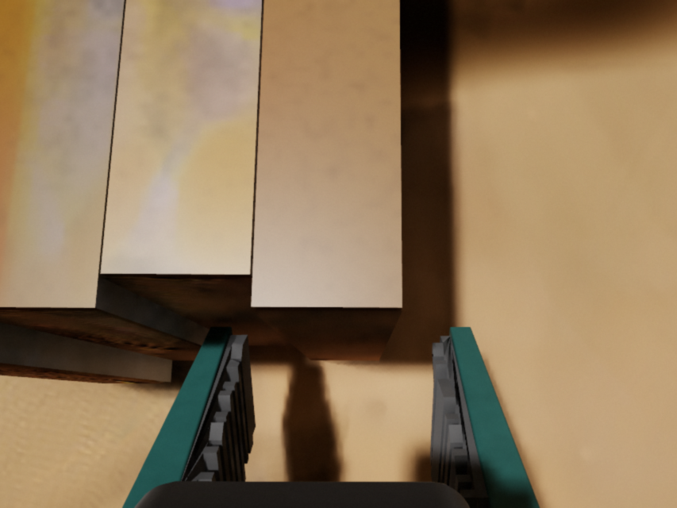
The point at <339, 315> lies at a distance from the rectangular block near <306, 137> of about 2.4 cm.
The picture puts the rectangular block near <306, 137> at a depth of 8.7 cm.
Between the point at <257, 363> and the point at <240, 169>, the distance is 10.7 cm.
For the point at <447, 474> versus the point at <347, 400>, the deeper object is the point at <347, 400>.
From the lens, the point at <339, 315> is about 8.7 cm away.
